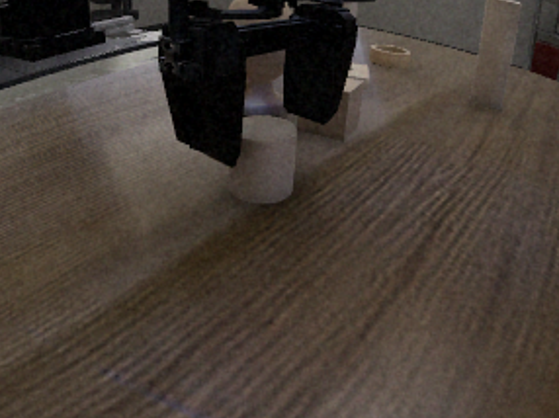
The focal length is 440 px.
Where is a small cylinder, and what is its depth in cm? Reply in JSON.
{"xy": [276, 163], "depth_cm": 17.8}
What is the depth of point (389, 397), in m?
0.11
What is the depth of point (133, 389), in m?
0.11
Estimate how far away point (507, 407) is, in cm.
10.0
